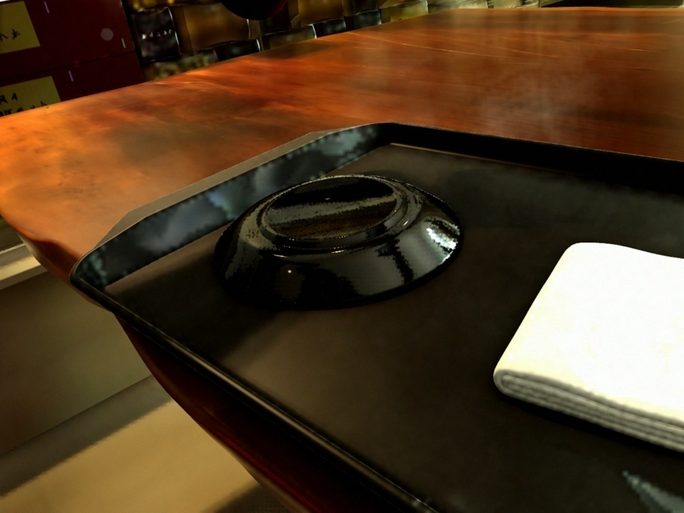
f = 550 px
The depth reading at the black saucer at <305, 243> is 30 cm.
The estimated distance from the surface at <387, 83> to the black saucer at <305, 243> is 46 cm.
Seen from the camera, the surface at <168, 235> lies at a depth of 36 cm.
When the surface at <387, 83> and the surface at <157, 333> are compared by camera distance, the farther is the surface at <387, 83>.
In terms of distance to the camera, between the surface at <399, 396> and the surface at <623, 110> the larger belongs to the surface at <623, 110>.
